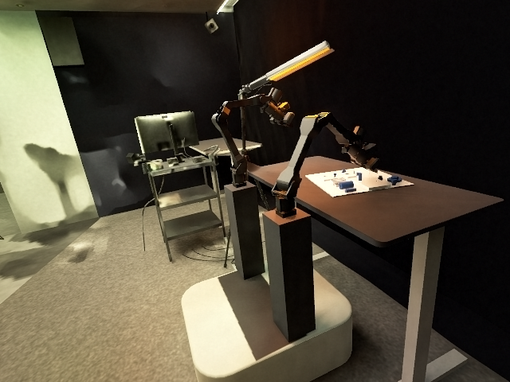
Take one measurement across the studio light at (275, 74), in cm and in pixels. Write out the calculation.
True size ≈ 60.0 cm
Edge pixels: (238, 94), (329, 45)
Apparent size = √((329 − 238)² + (94 − 45)²) = 103 px
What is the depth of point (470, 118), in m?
1.351
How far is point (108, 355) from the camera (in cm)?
153.2
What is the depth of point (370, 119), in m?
1.933
